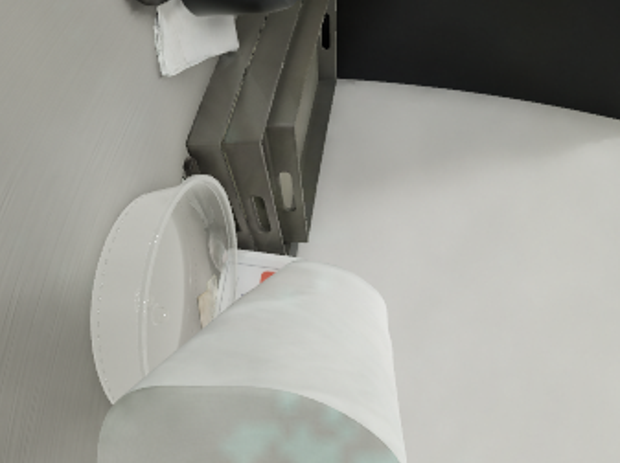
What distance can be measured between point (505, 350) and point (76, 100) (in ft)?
2.222

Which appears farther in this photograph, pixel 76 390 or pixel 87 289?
pixel 87 289

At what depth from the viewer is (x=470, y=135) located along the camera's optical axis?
945 millimetres

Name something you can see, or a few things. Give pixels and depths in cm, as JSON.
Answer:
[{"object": "white towel", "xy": [203, 35], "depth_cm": 53.5}, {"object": "grey tray", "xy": [273, 56], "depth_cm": 61.6}]

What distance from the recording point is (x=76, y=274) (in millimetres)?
342

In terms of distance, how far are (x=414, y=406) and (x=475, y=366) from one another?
0.382 feet

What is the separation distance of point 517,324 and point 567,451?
223mm

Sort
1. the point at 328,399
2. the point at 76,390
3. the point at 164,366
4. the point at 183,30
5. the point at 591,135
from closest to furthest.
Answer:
the point at 328,399 < the point at 164,366 < the point at 76,390 < the point at 183,30 < the point at 591,135

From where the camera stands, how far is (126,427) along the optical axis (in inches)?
4.95

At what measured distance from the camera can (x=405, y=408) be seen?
26.75 inches

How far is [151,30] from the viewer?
0.423 m

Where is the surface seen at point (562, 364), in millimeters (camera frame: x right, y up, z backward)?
(402, -209, -690)

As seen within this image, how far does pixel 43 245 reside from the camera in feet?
0.982

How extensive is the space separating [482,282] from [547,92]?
0.478 meters

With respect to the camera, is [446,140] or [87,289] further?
[446,140]

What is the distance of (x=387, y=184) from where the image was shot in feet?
2.920

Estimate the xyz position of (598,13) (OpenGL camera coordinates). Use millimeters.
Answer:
(515, 429, -745)

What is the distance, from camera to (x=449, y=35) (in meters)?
0.878
